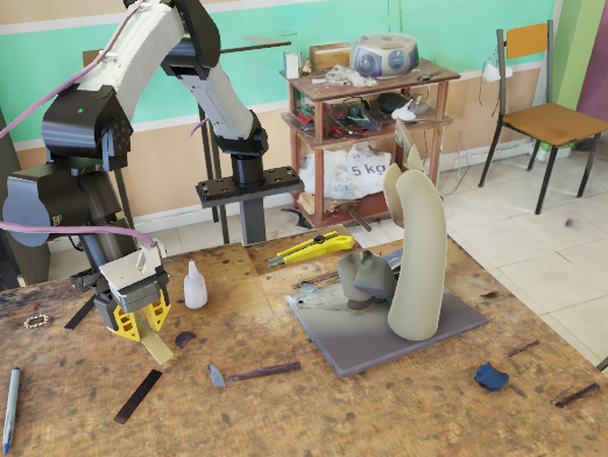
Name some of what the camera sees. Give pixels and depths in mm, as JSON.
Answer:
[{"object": "yellow utility knife", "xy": [291, 254], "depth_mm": 871}, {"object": "silver pen", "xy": [6, 430], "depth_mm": 580}, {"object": "rounded radio", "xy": [368, 60], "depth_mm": 2163}, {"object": "pale yellow-green strip", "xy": [152, 336], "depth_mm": 641}, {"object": "white bottle", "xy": [191, 289], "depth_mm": 747}, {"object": "brownish purple flat strip", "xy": [276, 370], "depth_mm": 655}]

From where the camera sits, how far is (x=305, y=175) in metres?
2.49

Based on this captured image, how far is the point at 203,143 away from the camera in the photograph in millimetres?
2380

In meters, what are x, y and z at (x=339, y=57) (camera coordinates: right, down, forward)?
(0.153, -0.739, 2.345)

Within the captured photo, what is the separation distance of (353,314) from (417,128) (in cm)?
171.3

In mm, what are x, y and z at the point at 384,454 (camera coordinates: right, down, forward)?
(83, 231, 553)

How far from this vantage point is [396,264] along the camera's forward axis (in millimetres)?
795

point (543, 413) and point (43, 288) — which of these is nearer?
point (543, 413)

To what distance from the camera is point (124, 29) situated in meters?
0.65

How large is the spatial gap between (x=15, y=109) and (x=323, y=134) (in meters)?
1.21

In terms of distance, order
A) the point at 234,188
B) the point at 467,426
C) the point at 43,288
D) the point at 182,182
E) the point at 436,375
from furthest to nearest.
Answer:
1. the point at 182,182
2. the point at 234,188
3. the point at 43,288
4. the point at 436,375
5. the point at 467,426

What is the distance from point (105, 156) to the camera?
1.873ft

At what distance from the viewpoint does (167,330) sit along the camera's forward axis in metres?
0.73

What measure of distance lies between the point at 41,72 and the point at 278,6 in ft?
3.21

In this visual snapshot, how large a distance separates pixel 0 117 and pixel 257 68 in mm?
1037

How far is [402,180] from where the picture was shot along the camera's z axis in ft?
2.20

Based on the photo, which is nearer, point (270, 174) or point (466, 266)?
point (466, 266)

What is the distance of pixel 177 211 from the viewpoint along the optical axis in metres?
2.56
